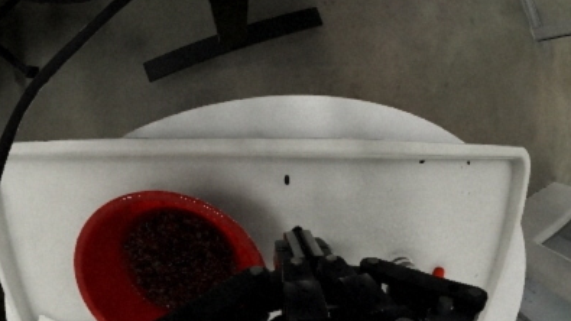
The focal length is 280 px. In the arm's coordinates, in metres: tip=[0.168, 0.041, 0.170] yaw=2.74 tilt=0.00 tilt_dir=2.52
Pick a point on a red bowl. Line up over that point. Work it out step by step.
Red bowl: pixel (119, 310)
Spot straight below the gripper: (278, 206)
Error right in the picture ≈ -0.148 m
Error up in the picture ≈ -0.092 m
Picture right, in the arm's axes = (cos(yaw), sin(yaw)) = (cos(2.74), sin(2.74)) = (-0.920, 0.391)
Picture up, in the arm's axes = (-sin(yaw), cos(yaw)) = (-0.391, -0.920)
Move = error right * picture right + error up * picture up = -0.148 * (-0.920, 0.391) + (-0.092) * (-0.391, -0.920) = (0.172, 0.027) m
Target = tip + move = (0.168, 0.041) + (0.172, 0.027) = (0.340, 0.068) m
Distance to move = sqrt(0.172^2 + 0.027^2) = 0.174 m
Lined up before moving (within 0.02 m)? 0.174 >= 0.02, so no
